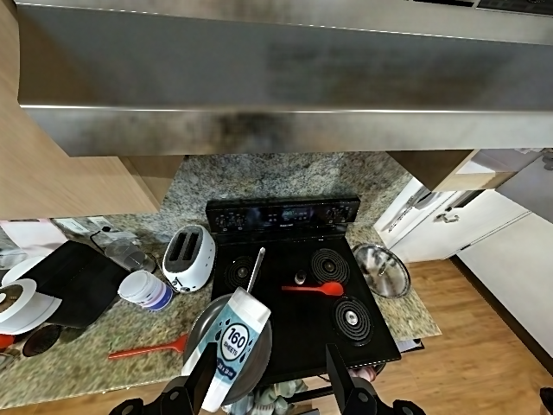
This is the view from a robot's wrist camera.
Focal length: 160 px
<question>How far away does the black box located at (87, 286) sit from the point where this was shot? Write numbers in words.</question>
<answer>Six hundred forty-seven millimetres</answer>
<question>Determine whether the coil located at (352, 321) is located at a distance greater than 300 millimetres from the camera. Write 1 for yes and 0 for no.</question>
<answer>1</answer>
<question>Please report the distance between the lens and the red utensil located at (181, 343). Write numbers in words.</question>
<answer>Six hundred fifty-seven millimetres</answer>
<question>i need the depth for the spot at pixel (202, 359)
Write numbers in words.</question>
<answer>One hundred twelve millimetres</answer>
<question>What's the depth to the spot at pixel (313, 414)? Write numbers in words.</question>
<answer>One thousand thirty-five millimetres</answer>
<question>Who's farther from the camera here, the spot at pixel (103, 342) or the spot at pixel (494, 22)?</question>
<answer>The spot at pixel (103, 342)</answer>
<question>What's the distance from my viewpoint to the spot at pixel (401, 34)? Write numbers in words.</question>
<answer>Two hundred fifteen millimetres</answer>
